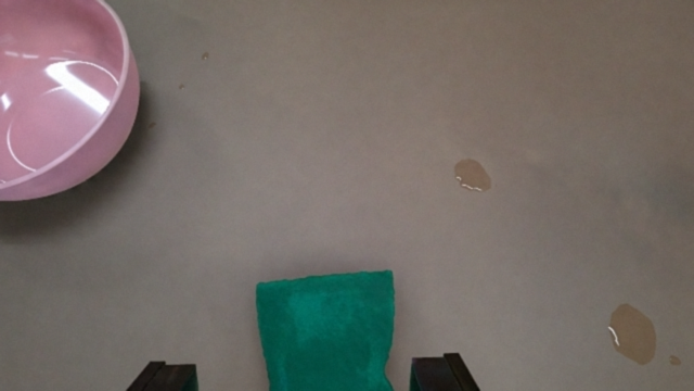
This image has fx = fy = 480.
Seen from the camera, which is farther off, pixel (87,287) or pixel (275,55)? Pixel (275,55)
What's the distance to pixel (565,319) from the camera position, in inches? 10.1 in
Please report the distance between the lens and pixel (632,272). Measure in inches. 10.4 in
